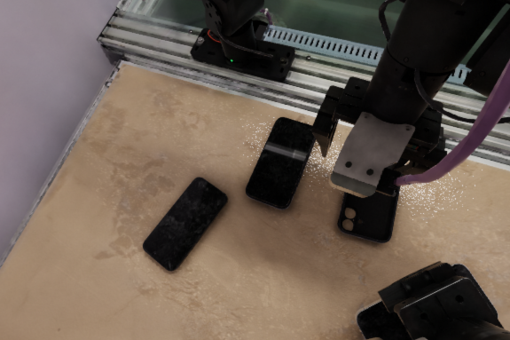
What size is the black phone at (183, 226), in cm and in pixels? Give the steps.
True span ≈ 14.7 cm
Edge pixels: (156, 260), (215, 186)
Apparent span = √((215 - 156)² + (260 - 186)²) = 95 px
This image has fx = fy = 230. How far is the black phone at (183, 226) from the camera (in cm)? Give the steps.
Distance from the camera = focal length · true span / apparent span = 230 · 14.7 / 95 = 35.6 cm
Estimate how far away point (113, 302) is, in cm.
36.3
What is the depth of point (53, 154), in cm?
49.7
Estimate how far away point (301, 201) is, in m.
0.371
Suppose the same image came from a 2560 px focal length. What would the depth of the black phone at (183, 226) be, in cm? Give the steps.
Distance from the camera = focal length · true span / apparent span = 2560 · 14.7 / 95 = 396.1 cm
